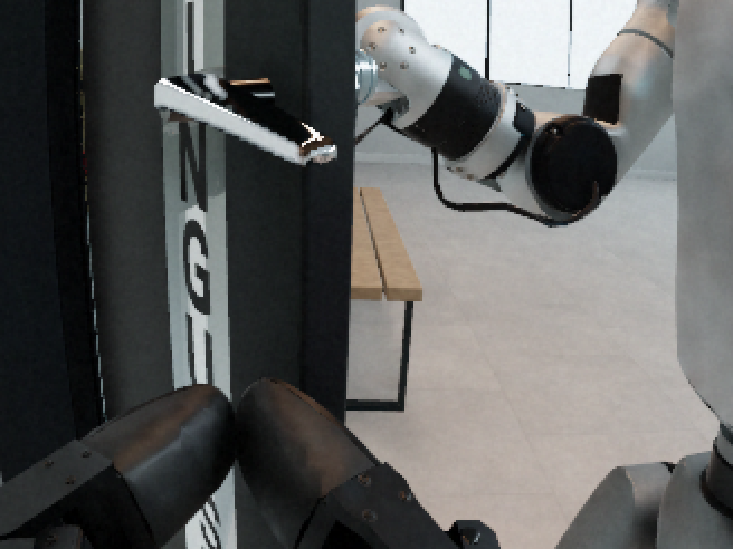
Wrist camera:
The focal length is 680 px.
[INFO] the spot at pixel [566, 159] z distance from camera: 16 inches
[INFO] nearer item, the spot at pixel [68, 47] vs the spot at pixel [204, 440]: the spot at pixel [204, 440]
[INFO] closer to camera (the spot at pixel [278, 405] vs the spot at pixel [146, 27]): the spot at pixel [278, 405]
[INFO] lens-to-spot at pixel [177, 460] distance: 4 inches
